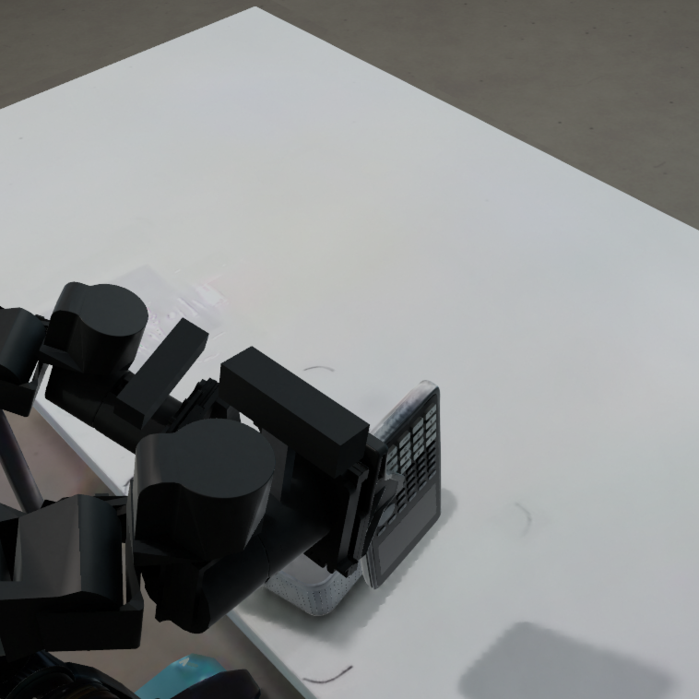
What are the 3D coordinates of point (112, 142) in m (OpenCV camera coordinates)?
(-0.355, -0.311, 1.620)

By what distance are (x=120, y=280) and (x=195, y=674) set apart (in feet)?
2.392

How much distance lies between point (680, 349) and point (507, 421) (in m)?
0.232

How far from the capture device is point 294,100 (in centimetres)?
168.2

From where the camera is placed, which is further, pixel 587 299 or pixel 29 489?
pixel 29 489

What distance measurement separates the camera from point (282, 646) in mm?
967

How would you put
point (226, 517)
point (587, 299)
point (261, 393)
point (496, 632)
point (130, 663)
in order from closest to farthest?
point (226, 517) → point (261, 393) → point (496, 632) → point (587, 299) → point (130, 663)

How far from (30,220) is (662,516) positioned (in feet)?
3.039

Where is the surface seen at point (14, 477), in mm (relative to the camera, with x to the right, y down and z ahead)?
(-574, 219, 1860)

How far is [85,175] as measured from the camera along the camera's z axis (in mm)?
1557

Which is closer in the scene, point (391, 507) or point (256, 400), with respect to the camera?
point (256, 400)

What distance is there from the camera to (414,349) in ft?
4.081

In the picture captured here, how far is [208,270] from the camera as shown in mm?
1376

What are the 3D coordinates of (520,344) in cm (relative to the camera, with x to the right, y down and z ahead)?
(19.8, -0.6, 123.8)

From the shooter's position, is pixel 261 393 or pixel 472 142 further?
pixel 472 142

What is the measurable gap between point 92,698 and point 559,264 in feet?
2.455

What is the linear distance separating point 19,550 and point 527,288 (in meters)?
0.850

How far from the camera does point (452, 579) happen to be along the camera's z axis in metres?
1.007

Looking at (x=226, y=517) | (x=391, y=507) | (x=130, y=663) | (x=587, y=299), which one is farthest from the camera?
(x=130, y=663)

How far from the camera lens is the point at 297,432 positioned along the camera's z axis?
59.0cm

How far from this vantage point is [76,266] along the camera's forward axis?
139.9 centimetres

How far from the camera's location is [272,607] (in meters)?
0.998

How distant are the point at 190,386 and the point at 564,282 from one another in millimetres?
472
